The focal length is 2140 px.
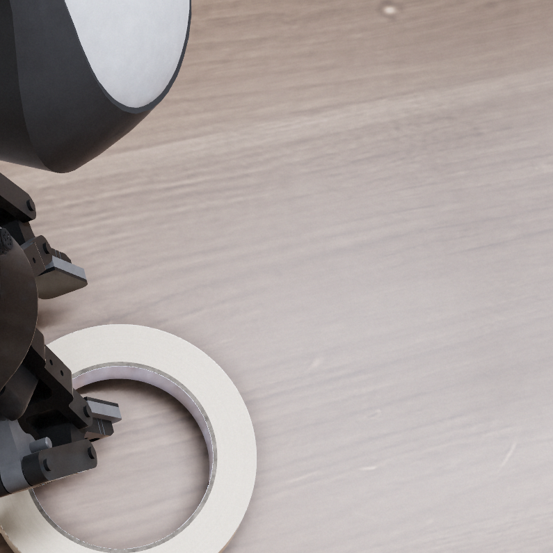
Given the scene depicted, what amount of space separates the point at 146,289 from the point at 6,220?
0.10 metres

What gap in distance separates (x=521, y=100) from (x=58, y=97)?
42.9 centimetres

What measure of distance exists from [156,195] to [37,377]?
0.16 meters

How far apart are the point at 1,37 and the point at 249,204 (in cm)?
38.4

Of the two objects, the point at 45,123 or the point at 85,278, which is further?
the point at 85,278

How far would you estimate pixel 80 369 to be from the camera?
92.1 cm

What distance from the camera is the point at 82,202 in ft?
3.17

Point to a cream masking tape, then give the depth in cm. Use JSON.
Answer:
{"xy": [192, 375], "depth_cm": 92.5}

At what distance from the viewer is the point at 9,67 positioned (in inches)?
23.66

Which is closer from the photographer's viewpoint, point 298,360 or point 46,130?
point 46,130

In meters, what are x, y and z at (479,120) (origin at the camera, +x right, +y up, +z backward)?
(0.095, 0.073, -0.996)

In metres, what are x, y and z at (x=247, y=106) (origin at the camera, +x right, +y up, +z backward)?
(-0.013, 0.079, -0.987)

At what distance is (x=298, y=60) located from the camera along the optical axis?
3.268ft

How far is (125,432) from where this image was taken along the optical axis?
3.082 feet

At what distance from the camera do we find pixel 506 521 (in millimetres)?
944

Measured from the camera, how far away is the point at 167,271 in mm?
962

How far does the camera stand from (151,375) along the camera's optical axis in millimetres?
931

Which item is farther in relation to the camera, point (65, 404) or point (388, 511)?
point (388, 511)
